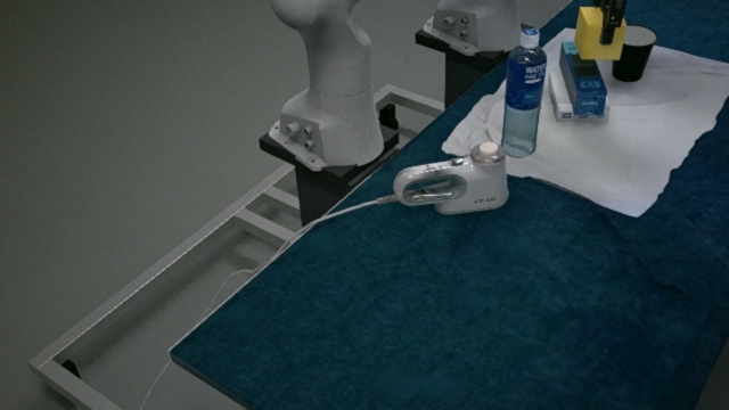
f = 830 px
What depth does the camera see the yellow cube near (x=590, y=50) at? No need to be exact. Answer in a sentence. The yellow cube near (x=590, y=50) sits about 1.5 m away.
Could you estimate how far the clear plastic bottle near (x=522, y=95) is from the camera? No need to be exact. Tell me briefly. Estimated at 1.4 m.
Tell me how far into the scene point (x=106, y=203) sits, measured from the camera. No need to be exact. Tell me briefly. Looks like 2.6 m.
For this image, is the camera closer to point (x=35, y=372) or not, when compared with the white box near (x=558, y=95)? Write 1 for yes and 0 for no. 0
